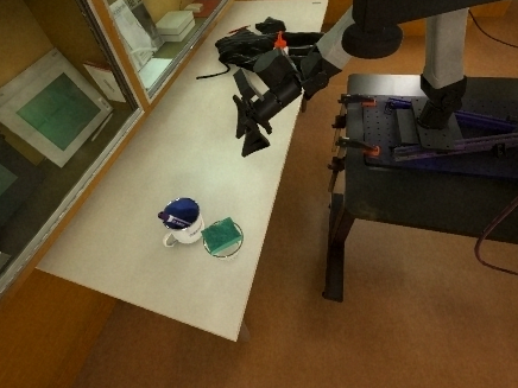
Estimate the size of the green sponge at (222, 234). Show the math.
Real span ≈ 7.6 cm
Endpoints: (206, 243), (236, 228)
Span in pixels = √((236 − 206)² + (243 − 228)²) = 34 px
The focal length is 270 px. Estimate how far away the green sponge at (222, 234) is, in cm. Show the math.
Distance from the camera = focal length × real span / span in pixels = 270 × 7.6 / 34 = 60.4 cm
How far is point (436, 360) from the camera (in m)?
1.097
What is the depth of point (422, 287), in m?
1.265
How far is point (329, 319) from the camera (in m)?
1.240
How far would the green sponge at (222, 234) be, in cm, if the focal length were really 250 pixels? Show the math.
Distance from the camera = focal length × real span / span in pixels = 250 × 7.6 / 34 = 55.9 cm
